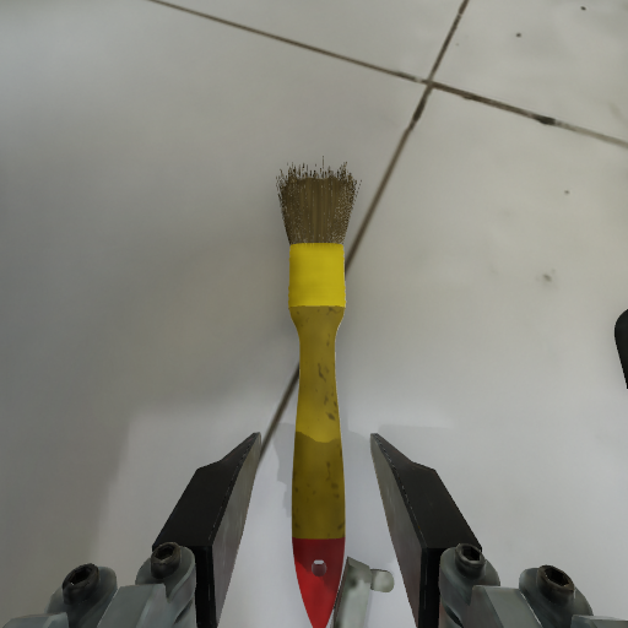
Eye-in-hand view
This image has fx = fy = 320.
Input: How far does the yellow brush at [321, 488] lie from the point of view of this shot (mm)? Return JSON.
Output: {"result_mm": 121}
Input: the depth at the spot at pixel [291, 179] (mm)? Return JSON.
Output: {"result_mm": 161}
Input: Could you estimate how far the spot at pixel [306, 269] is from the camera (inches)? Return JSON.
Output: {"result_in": 5.9}
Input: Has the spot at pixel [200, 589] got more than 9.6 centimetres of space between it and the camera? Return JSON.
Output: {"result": false}
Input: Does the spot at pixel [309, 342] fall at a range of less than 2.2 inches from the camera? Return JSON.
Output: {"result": false}
